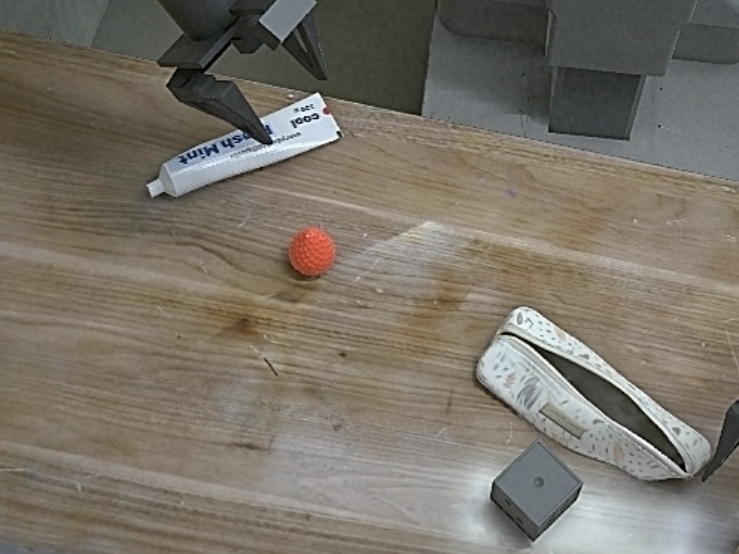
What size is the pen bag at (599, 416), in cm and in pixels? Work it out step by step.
Real span ≈ 20.0 cm
Edges: (494, 336), (678, 477)
Apparent span = √((678 − 494)² + (477 − 336)²) = 232 px
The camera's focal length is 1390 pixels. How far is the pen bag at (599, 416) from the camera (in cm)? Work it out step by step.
Depth = focal length × real span / apparent span = 1390 × 20.0 / 232 = 119.8 cm
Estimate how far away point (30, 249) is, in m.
1.238
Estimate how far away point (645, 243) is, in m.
1.297
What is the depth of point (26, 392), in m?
1.183
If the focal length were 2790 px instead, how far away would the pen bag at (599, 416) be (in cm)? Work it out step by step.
Depth = focal length × real span / apparent span = 2790 × 20.0 / 232 = 240.5 cm
